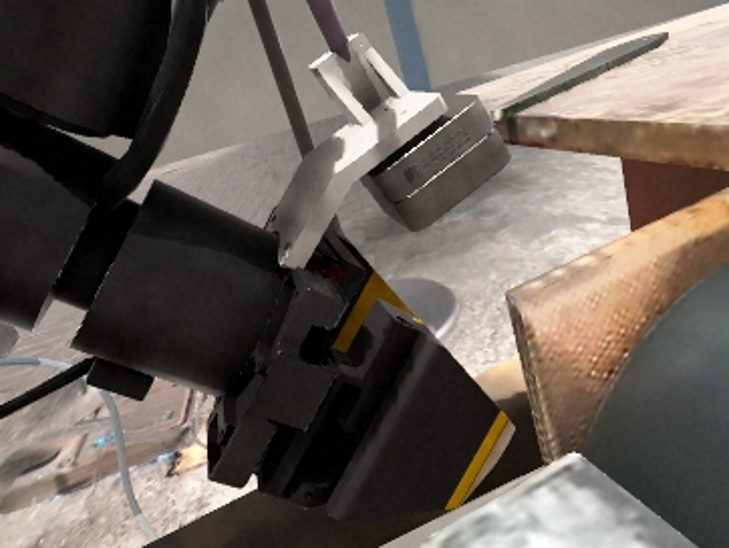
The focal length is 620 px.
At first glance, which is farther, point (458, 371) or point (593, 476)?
point (458, 371)

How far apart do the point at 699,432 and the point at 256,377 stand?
4.73 inches

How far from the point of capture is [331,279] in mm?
191

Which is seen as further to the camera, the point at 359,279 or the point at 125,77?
the point at 359,279

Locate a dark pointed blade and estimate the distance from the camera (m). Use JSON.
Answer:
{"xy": [591, 69], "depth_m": 0.254}

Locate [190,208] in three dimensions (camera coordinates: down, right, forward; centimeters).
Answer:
(-2.0, -5.2, 18.9)

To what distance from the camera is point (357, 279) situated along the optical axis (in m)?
0.195

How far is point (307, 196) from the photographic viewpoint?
0.195 metres

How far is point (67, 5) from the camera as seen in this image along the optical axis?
5.70 inches

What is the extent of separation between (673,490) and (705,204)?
6.8 centimetres

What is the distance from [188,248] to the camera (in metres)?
0.181

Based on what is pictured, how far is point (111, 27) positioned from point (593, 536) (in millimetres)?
150

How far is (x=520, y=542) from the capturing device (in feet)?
0.350

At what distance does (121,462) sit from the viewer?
64.8cm

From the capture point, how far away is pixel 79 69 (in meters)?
0.152

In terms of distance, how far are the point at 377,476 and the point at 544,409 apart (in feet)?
0.205

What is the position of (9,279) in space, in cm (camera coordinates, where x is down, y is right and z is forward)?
(0.1, -9.0, 16.7)

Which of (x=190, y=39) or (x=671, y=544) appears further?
(x=190, y=39)
